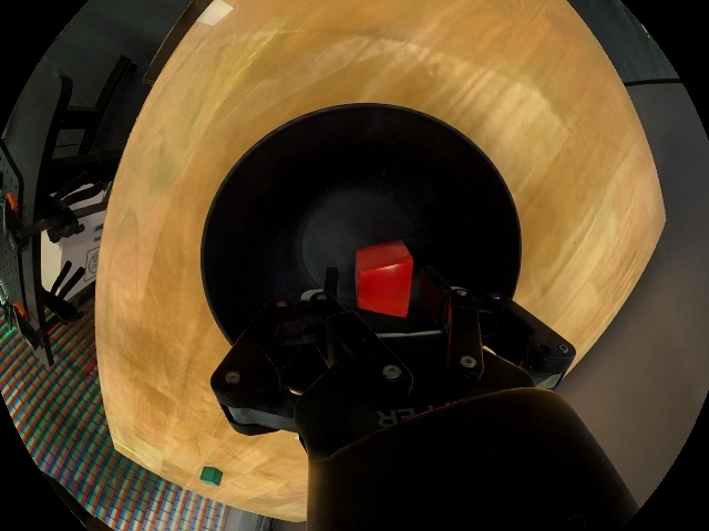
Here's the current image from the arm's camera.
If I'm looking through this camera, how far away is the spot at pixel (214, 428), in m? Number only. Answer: 0.273
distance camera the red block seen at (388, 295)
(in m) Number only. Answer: 0.151
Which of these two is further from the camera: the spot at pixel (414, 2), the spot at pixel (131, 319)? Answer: spot at pixel (131, 319)
